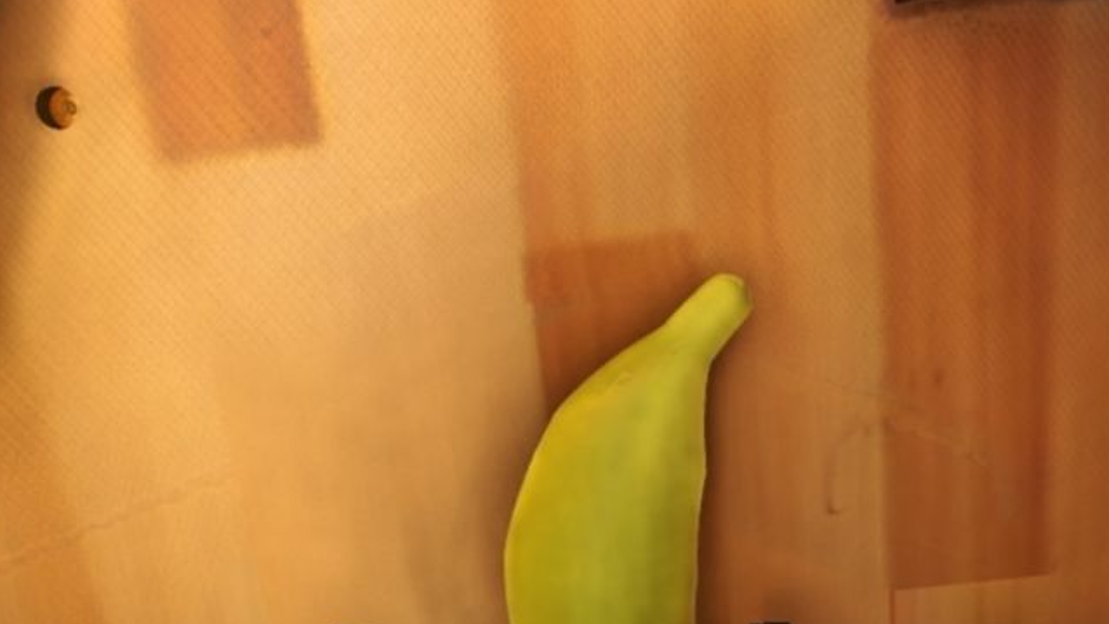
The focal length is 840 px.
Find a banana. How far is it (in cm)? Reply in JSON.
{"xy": [616, 471], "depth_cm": 13.0}
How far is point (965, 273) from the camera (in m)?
0.145
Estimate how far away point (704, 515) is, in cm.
15.7
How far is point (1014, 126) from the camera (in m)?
0.139
